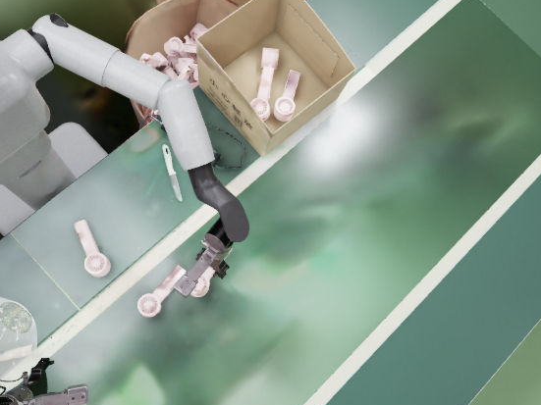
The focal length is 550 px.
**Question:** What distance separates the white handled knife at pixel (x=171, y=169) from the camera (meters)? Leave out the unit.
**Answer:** 1.65

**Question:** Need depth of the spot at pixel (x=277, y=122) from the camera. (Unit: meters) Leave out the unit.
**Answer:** 1.73

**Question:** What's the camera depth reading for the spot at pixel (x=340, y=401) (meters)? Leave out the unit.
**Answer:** 1.53

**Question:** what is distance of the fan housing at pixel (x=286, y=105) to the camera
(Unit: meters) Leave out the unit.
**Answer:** 1.70

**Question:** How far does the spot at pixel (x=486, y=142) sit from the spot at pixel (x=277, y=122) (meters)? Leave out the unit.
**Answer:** 0.69

